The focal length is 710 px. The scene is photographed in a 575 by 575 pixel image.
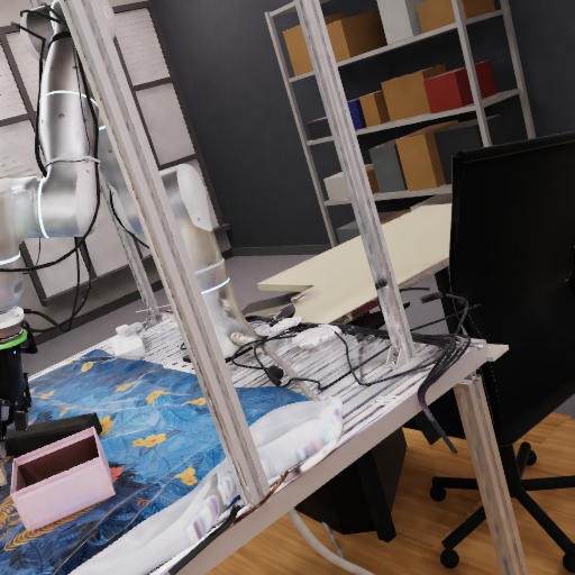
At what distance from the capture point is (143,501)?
1.11 m

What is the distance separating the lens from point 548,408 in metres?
1.68

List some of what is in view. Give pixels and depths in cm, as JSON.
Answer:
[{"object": "crumpled tissue", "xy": [321, 332], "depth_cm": 151.8}, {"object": "pink box", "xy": [72, 473], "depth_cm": 113.0}]

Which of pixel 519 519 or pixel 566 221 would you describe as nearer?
pixel 566 221

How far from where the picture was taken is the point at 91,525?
42.80 inches

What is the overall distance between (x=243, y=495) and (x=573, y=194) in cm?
113.2

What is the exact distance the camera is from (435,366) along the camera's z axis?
1250 mm

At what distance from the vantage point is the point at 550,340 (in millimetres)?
1704

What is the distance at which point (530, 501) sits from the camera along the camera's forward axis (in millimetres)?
1869

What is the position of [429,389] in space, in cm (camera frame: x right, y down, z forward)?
(24.5, 17.5, 123.0)

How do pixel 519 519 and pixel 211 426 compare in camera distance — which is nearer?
pixel 211 426

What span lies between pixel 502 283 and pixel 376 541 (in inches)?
35.69

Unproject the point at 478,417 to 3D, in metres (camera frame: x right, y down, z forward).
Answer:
(0.360, 0.244, 1.342)

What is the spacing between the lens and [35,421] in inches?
63.82

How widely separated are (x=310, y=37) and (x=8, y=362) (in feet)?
2.39

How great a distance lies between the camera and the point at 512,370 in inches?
62.96

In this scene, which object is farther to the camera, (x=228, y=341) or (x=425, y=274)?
(x=425, y=274)

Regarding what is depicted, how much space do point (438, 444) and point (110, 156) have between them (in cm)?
157.5
